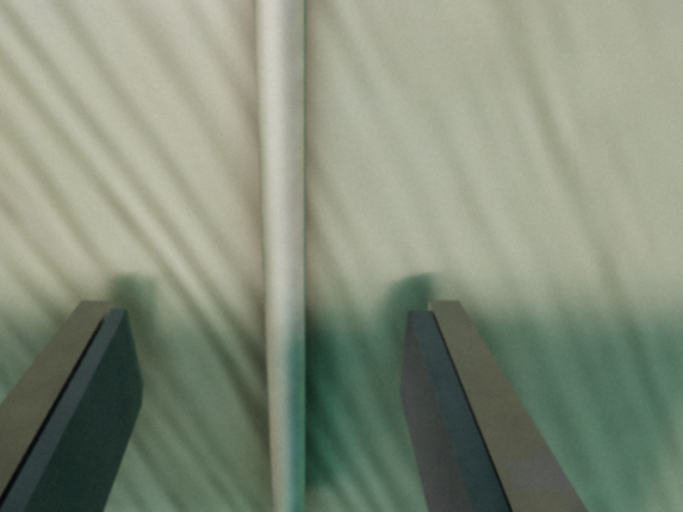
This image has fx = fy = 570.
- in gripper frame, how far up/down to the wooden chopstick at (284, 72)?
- Move 3.6 centimetres up.
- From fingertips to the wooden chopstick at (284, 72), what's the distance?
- 3.7 centimetres away.
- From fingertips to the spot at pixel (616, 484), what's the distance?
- 7.9 centimetres away.
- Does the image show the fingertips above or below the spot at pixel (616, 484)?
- The fingertips appear above the spot at pixel (616, 484) in the image.
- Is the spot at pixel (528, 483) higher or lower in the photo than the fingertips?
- In the photo, the spot at pixel (528, 483) appears lower than the fingertips.
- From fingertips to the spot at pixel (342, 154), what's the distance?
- 2.9 centimetres away.
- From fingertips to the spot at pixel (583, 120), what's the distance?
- 5.4 centimetres away.
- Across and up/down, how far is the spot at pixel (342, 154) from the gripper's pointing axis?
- Shift 1.0 centimetres right and 2.4 centimetres up.
